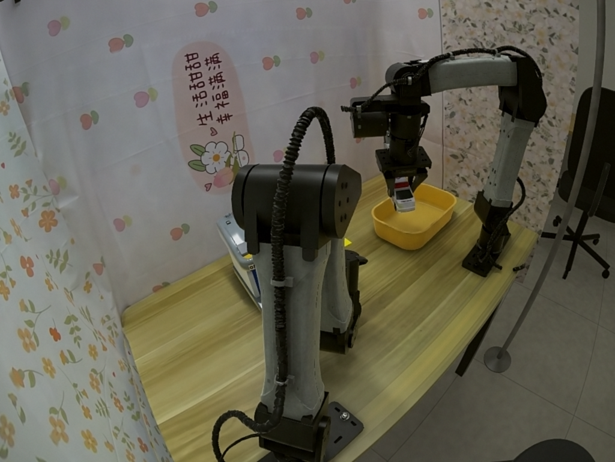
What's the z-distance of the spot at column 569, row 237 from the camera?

149.0 cm

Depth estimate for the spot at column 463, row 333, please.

50.5 cm

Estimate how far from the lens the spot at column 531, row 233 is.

69.5 cm

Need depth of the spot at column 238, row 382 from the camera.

48.8 cm

